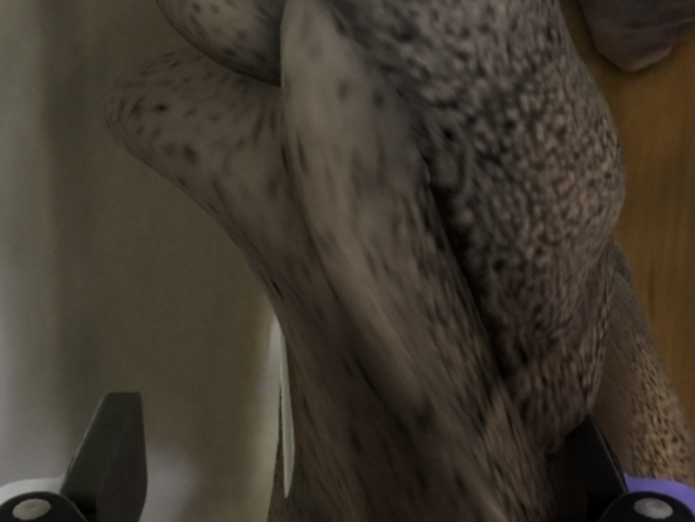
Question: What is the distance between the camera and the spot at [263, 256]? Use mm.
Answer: 149 mm

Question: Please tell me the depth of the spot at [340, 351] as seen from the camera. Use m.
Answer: 0.140 m

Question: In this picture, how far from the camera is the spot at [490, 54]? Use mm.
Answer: 152 mm

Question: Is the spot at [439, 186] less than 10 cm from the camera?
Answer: no

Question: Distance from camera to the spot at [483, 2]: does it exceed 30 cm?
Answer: no

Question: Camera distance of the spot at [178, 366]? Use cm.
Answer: 34.4 cm

